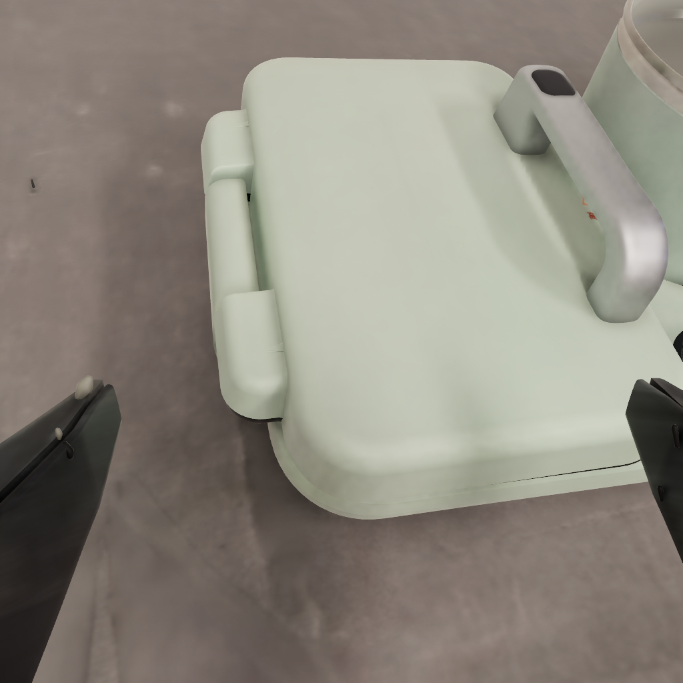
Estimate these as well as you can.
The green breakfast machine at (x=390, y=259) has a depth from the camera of 25.5cm.
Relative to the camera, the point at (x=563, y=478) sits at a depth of 24.5cm.
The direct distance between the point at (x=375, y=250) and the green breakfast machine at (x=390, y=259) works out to 0.8cm.
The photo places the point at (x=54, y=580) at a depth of 8.7cm.
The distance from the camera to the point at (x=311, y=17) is 54.0cm.
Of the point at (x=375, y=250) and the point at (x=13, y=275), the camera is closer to the point at (x=375, y=250).
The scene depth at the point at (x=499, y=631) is 25.9cm.
